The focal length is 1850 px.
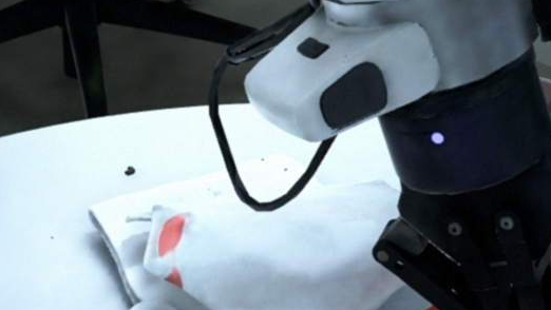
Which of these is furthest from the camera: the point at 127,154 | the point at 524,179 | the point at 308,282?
the point at 127,154

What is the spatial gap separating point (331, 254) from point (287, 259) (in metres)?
0.026

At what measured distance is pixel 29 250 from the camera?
1.162 m

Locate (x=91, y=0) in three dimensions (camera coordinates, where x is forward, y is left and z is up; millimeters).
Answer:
(2738, 272, 229)

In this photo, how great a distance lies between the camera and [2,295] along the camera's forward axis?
1120 mm

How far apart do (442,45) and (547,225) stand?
112 mm

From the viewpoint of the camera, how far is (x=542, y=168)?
0.838 metres

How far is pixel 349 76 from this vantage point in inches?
30.97

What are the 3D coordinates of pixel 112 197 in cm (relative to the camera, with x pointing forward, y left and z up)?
(121.8, 10.7, -2.8)

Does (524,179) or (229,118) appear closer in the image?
(524,179)

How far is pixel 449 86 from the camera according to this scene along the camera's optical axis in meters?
0.799

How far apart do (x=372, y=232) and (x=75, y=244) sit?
0.206 m

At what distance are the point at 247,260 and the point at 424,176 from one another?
25.0 centimetres

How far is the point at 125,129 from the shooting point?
1.295m

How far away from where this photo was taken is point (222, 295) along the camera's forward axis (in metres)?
1.062

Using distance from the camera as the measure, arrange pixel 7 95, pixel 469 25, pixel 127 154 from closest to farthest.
pixel 469 25, pixel 127 154, pixel 7 95

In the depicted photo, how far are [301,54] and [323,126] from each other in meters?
0.044

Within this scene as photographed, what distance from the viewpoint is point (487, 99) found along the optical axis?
0.810m

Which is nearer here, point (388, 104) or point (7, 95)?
point (388, 104)

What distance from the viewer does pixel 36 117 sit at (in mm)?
2763

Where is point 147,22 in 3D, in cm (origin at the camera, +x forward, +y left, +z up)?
(275.9, 19.1, 19.7)

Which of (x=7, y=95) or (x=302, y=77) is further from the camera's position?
(x=7, y=95)

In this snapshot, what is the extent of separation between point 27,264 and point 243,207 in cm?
14.4
